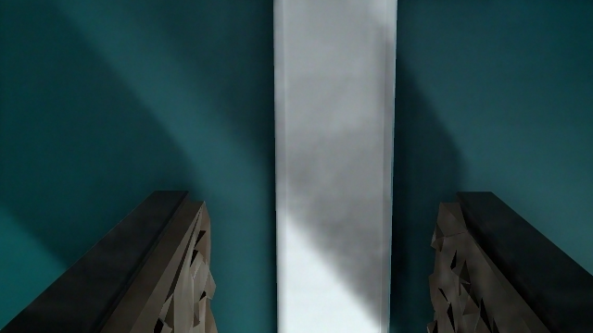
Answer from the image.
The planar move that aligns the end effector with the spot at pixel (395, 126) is 0.009 m to the right and 0.020 m up.
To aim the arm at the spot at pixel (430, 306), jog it 0.014 m to the right and 0.003 m down.
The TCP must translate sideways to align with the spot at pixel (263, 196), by 0.007 m to the left.
